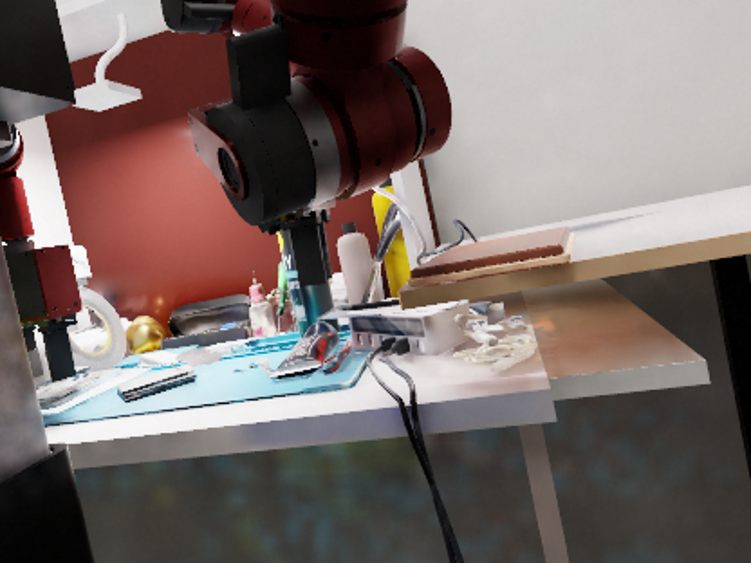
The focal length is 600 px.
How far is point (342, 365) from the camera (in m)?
0.636
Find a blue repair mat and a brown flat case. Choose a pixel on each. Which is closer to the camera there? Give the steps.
Blue repair mat: pixel (103, 406), depth ≈ 69.7 cm
Brown flat case: pixel (533, 255), depth ≈ 45.2 cm
Comparison: 45.2 < 69.7
Closer to the camera: brown flat case
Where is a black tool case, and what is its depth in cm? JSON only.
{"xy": [181, 318], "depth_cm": 100.7}
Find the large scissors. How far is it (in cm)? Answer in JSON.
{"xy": [385, 240], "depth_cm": 81.6}
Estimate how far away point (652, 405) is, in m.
0.911
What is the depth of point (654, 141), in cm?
87.7
